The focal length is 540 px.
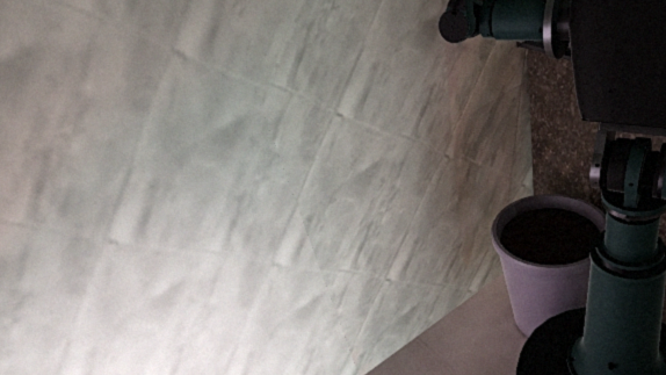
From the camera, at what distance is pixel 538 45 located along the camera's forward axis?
1.585m

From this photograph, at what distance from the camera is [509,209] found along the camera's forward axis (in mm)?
1791

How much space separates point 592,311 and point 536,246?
0.403 metres

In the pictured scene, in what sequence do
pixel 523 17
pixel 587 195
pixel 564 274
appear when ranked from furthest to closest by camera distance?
pixel 587 195
pixel 564 274
pixel 523 17

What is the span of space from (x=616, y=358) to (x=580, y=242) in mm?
429

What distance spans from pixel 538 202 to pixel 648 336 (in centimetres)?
64.2

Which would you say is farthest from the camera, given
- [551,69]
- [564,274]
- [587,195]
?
[587,195]

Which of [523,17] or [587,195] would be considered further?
[587,195]

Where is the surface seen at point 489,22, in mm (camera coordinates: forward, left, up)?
(1162, -343, 357)

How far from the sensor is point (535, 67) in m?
1.702

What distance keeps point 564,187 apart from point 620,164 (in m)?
0.866

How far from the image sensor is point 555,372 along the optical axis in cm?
144.2

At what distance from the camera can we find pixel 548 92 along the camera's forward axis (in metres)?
1.706

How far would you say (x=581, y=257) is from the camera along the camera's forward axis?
1.584m

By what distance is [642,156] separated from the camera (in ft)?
3.296

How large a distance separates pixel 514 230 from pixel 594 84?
810 millimetres

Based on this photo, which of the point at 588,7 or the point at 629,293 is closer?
the point at 588,7

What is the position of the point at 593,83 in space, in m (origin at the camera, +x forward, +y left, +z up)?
(1.015, -0.499, 0.198)

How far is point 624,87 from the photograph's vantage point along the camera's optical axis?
3.212 feet

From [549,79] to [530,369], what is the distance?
2.875 ft

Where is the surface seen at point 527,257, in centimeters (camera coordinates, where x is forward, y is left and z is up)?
(163.7, -60.4, -21.4)

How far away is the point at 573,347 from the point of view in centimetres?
146.9

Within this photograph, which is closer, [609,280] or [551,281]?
[609,280]
